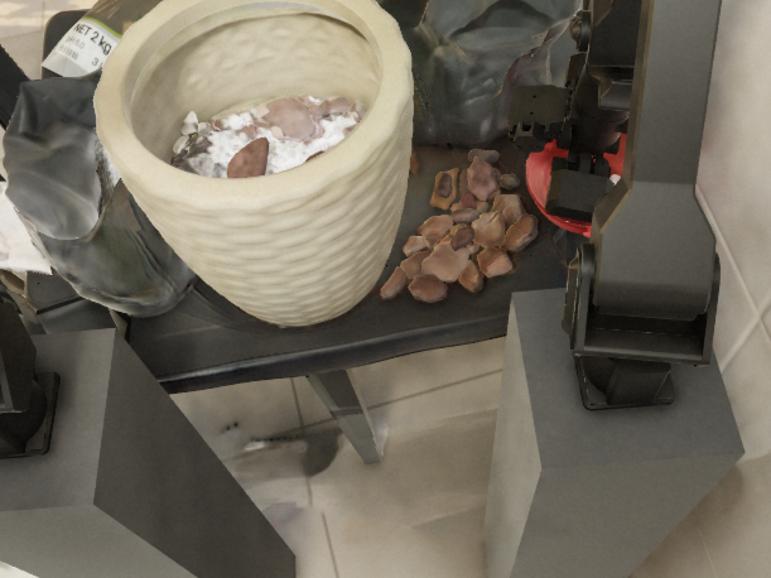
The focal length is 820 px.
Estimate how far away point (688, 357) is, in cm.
52.1
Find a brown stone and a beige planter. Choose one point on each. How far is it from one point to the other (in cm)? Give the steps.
Brown stone: at (294, 116), depth ≈ 83.4 cm
Beige planter: at (221, 226), depth ≈ 62.8 cm
Offset across the image ≈ 11.7 cm
Depth offset = 83.4 - 62.8 = 20.6 cm
Straight-line distance = √(offset across the image² + depth offset²) = √(11.7² + 20.6²) = 23.7 cm
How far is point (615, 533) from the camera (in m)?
0.758
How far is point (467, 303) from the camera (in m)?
0.859
